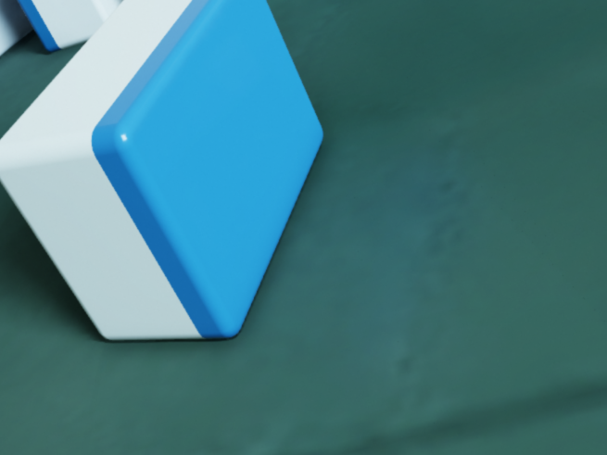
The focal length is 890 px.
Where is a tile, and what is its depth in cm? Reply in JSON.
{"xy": [196, 116], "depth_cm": 11.3}
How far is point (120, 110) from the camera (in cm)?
10.4
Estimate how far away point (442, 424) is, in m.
0.091
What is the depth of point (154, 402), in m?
0.111
